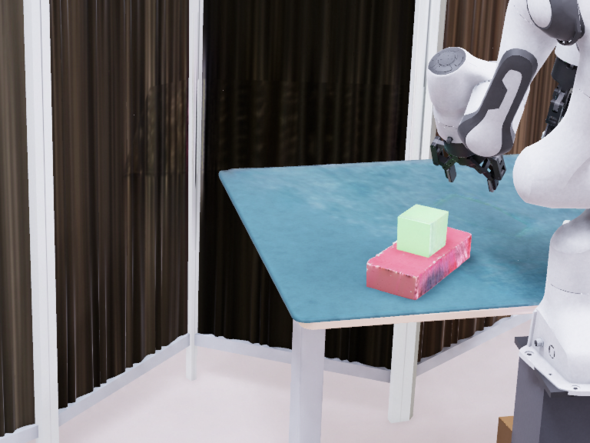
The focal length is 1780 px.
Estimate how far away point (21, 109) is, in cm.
369.0
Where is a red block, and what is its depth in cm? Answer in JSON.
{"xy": [399, 266], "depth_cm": 330.5}
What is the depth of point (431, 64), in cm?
315.7
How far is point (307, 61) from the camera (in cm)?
406.3
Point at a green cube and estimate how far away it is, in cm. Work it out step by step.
Location: (422, 240)
Endpoints: (397, 228), (446, 233)
Size in the image = sqrt((446 - 397)^2 + (233 - 228)^2) = 49 px
Actual size ≈ 9.8 cm
Depth = focal length * actual size / size in the image = 1780 * 9.8 / 49 = 356.0 cm
